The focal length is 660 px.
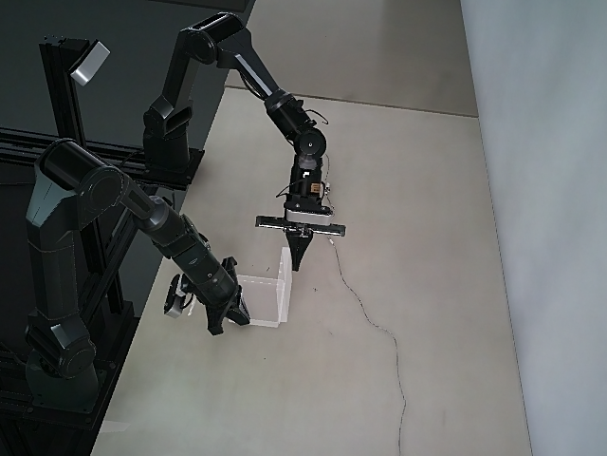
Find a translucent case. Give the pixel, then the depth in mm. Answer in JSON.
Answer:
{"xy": [268, 312], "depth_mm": 1241}

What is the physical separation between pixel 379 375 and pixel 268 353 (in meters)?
0.200

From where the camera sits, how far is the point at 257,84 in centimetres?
116.5

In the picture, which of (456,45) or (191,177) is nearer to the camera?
(191,177)

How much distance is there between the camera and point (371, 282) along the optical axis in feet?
4.324

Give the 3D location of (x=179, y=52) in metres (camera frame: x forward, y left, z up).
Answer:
(1.244, 0.234, 0.331)

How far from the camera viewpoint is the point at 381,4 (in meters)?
2.252

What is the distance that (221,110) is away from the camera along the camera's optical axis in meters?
1.722

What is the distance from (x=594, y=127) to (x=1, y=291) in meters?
1.072

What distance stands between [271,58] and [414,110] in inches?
17.91

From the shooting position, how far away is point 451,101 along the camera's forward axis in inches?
72.02

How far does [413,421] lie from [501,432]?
0.146 m

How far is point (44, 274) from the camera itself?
2.830ft

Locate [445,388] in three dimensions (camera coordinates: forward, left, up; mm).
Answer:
(1149, -248, -279)

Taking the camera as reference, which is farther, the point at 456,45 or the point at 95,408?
the point at 456,45

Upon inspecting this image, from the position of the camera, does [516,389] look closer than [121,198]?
No

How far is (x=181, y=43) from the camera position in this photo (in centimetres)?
122.1

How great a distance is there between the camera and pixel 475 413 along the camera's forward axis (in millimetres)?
1117
